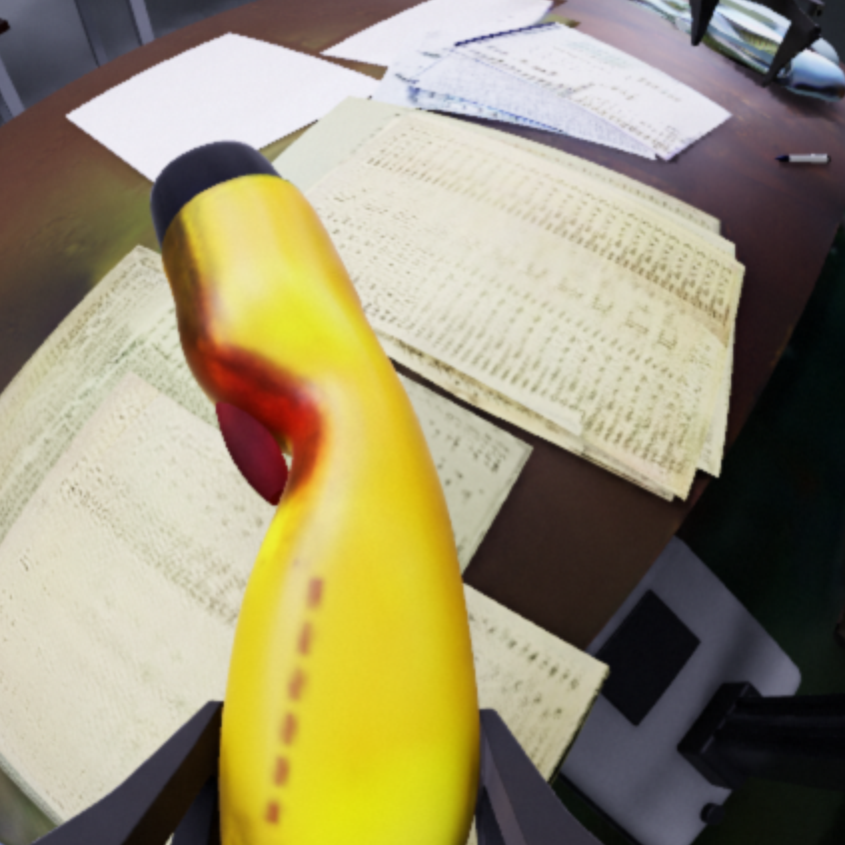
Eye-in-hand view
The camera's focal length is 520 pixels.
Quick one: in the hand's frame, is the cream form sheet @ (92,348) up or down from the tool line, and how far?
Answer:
0.04m up.
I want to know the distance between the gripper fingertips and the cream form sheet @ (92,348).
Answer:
0.26m.
